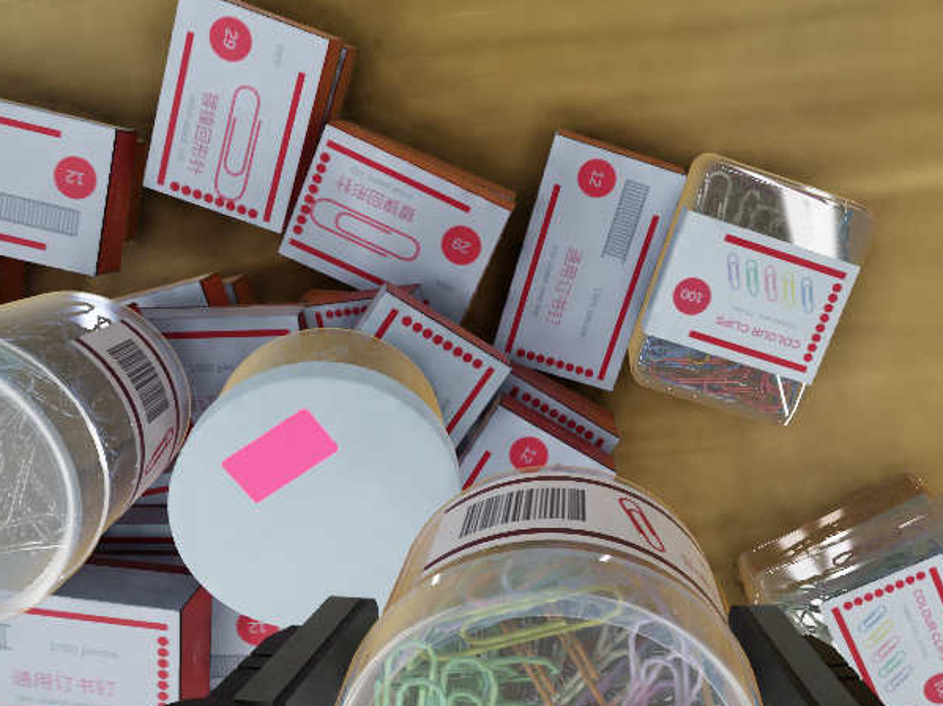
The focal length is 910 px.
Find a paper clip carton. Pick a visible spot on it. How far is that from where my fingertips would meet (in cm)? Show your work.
Where the fingertips would meet: pixel (552, 658), depth ≈ 14.7 cm
Paper clip carton: pixel (366, 202), depth ≈ 24.1 cm
Ahead = object depth - fingertip depth = 24.1 - 14.7 = 9.4 cm
Right of the fingertips ≈ -5.3 cm
Down from the fingertips ≈ -9.0 cm
Total distance = √(ahead² + right² + down²) = √(9.4² + (-5.3)² + (-9.0)²) = 14.1 cm
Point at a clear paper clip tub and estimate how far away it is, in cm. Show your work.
Location: (625, 531)
Edges: (416, 537), (699, 548)
Size in pixels = √((699 - 416)² + (548 - 537)²) = 283 px
Physical size ≈ 4.5 cm
Distance from the camera = focal length × physical size / size in pixels = 910 × 4.5 / 283 = 14.5 cm
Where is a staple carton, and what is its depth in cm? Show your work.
Location: (592, 284)
Edges: (551, 373), (623, 148)
Size in pixels = √((623 - 551)² + (373 - 148)²) = 236 px
Physical size ≈ 6.9 cm
Distance from the camera = focal length × physical size / size in pixels = 910 × 6.9 / 236 = 26.6 cm
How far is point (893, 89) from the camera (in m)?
0.262
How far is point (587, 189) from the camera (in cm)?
25.5
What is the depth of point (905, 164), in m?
0.269
